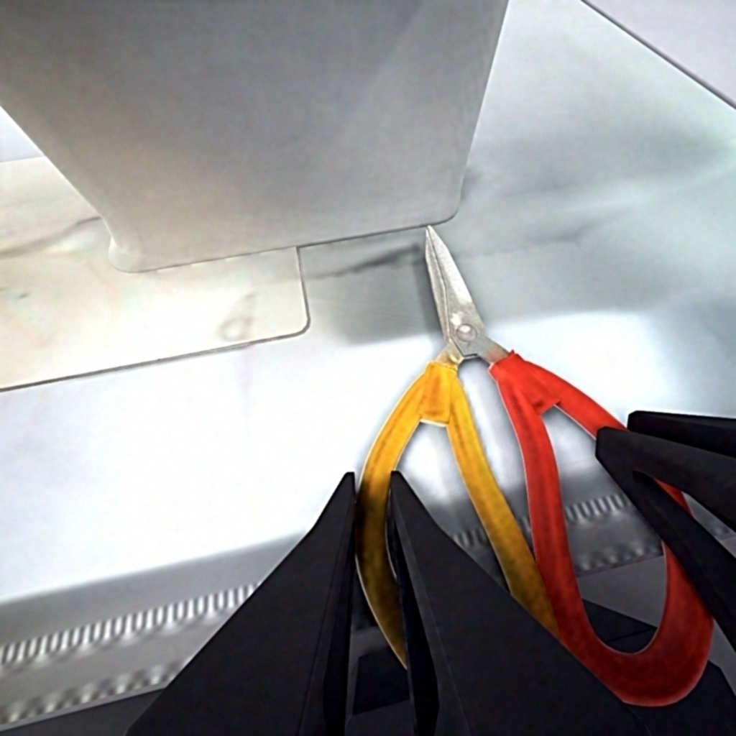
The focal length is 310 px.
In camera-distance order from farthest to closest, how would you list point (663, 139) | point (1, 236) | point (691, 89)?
point (691, 89) > point (663, 139) > point (1, 236)

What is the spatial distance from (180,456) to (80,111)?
12.4cm

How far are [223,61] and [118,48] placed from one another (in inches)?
1.17

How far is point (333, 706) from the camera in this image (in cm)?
6.9

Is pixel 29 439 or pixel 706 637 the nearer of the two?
pixel 706 637

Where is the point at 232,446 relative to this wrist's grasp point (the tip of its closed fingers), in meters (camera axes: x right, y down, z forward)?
(-0.054, -0.010, 0.013)

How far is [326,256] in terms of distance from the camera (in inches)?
6.42

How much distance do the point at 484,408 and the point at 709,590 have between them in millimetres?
74

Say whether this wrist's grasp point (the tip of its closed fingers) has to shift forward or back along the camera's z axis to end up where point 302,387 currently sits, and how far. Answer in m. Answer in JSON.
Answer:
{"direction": "forward", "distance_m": 0.023}

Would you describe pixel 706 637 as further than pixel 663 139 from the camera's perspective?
No

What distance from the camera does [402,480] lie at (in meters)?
0.095

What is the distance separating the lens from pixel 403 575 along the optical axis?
86mm

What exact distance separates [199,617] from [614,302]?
8.20 inches

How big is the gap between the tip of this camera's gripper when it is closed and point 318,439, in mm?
28

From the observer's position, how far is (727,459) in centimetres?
7.4

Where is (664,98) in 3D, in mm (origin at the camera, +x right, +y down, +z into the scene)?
(218, -199, 226)

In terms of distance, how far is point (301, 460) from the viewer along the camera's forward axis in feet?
0.384

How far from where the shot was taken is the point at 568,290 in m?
0.150

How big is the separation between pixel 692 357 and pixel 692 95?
0.239 meters

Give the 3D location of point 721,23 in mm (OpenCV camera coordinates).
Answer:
(323, -315, 281)

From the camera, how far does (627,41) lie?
268mm

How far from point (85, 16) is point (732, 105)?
1.261 ft

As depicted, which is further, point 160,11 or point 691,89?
point 691,89

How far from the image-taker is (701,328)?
13.9 cm

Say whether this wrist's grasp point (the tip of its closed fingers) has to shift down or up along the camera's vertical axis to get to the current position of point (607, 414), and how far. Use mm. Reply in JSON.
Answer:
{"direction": "up", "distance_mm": 24}

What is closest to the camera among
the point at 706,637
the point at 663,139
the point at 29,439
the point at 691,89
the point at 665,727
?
the point at 706,637

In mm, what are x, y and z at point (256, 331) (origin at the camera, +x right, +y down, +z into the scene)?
(-51, -17, 142)
